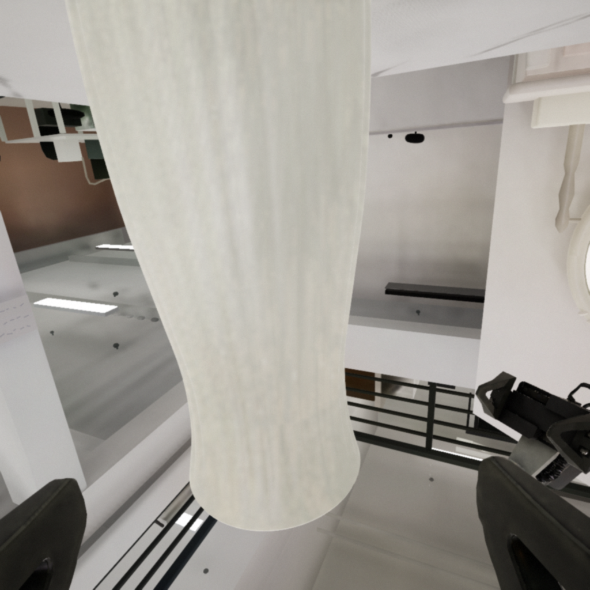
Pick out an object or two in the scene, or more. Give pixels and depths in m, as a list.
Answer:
- white vase (178, 131): 0.100 m

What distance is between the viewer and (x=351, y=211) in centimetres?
12.6

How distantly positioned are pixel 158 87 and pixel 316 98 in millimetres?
39

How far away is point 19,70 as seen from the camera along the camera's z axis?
0.385 metres

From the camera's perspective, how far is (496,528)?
0.086 meters

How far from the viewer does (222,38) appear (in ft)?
0.301

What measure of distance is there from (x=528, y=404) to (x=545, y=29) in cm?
45.0

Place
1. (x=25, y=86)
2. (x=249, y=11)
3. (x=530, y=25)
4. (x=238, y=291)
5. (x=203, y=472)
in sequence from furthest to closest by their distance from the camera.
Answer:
(x=25, y=86) > (x=530, y=25) > (x=203, y=472) > (x=238, y=291) > (x=249, y=11)

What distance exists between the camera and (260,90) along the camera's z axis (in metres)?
0.097

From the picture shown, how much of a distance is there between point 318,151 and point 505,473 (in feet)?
0.292

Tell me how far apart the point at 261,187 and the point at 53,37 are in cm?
31.9

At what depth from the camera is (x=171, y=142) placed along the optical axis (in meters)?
0.101

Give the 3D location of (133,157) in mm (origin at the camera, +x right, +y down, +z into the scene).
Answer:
(-44, -38, 108)

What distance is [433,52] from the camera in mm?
443

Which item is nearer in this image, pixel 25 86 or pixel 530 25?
pixel 530 25

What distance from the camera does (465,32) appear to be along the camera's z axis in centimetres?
37.9

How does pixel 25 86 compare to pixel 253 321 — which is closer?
pixel 253 321

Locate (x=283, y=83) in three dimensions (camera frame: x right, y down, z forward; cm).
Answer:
(-0.3, -5.2, 9.8)
